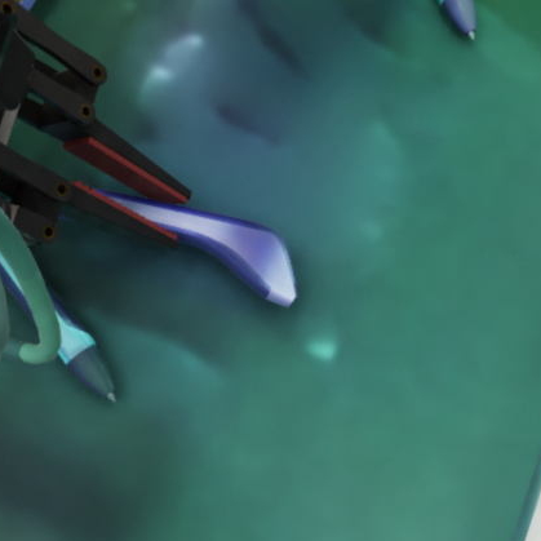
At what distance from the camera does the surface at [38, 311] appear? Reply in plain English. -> Around 20.8 centimetres.
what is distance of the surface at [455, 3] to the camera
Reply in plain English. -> 39.1 centimetres or so.
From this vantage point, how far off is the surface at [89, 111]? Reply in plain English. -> Estimated at 25.8 centimetres.
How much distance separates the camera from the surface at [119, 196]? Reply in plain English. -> That's 31.7 centimetres.
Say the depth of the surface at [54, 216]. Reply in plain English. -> 25.0 centimetres from the camera.
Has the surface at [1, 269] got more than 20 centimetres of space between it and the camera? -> Yes
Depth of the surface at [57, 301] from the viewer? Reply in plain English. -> It's roughly 31.2 centimetres from the lens.
